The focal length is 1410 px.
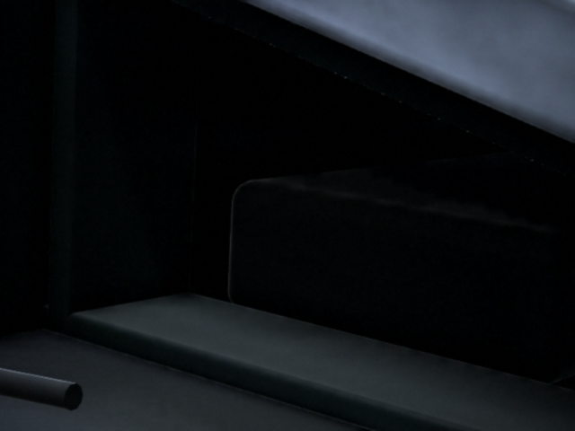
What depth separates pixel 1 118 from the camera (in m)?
0.32

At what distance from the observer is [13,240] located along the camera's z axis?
323 millimetres

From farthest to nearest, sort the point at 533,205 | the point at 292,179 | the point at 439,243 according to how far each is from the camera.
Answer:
the point at 292,179 > the point at 533,205 > the point at 439,243

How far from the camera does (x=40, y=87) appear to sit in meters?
0.32

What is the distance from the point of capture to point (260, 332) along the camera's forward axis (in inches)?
12.50

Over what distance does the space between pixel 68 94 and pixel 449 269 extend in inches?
3.70

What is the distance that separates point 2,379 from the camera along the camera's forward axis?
0.21 metres

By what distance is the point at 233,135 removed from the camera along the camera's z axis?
1.225 feet

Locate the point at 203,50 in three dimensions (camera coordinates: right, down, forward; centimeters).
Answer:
(-2.1, -4.2, 36.0)

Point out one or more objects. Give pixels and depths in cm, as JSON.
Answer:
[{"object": "dark cylinder", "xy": [62, 394], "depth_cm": 20.1}]

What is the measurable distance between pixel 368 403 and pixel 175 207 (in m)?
0.10

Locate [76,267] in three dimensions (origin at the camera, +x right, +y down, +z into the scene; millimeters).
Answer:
(-48, 12, 325)

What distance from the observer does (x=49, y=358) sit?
1.017 ft

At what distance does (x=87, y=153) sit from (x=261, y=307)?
60 millimetres

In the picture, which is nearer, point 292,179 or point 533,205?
point 533,205

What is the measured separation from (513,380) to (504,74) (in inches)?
3.30

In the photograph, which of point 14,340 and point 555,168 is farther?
point 14,340

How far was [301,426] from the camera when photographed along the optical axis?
0.27 metres
